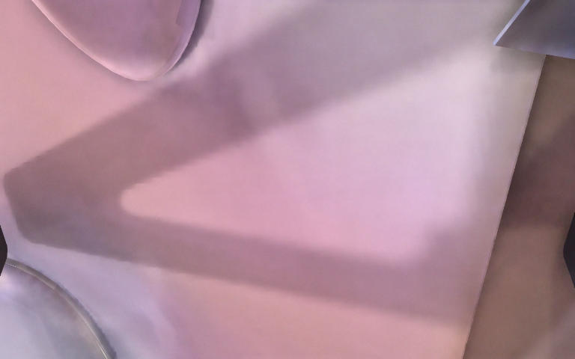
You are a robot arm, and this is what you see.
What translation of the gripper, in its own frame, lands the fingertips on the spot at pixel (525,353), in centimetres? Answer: right by 5.3 centimetres, down by 4.0 centimetres and forward by 0.6 centimetres
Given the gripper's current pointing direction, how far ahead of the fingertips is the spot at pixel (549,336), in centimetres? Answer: around 0.5 centimetres
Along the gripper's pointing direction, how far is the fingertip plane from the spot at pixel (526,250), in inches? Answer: around 0.3 inches
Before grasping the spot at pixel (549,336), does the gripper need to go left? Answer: no
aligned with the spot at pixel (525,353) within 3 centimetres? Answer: no
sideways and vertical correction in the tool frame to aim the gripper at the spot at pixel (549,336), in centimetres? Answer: right by 5.6 centimetres and down by 3.4 centimetres
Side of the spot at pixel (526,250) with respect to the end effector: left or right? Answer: right
